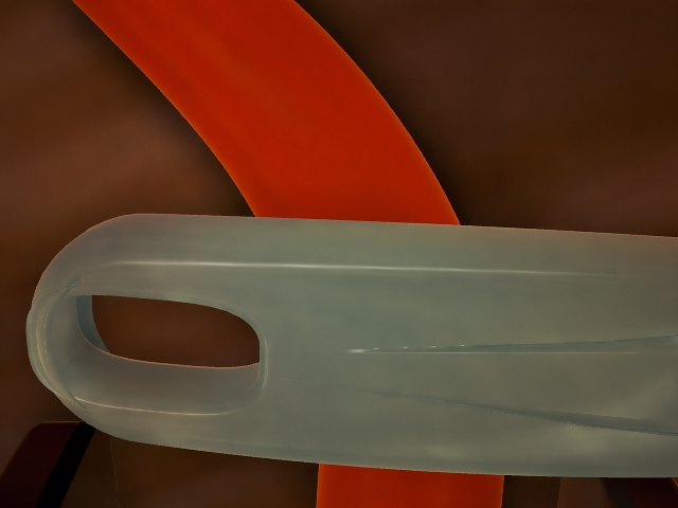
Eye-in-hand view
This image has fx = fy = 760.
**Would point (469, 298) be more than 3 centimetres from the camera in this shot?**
Yes

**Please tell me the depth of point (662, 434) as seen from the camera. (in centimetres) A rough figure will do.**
Approx. 5 centimetres

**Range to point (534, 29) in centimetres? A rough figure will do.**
Approx. 7 centimetres

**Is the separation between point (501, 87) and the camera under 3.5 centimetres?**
No

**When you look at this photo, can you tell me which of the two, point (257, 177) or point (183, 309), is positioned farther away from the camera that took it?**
Point (183, 309)

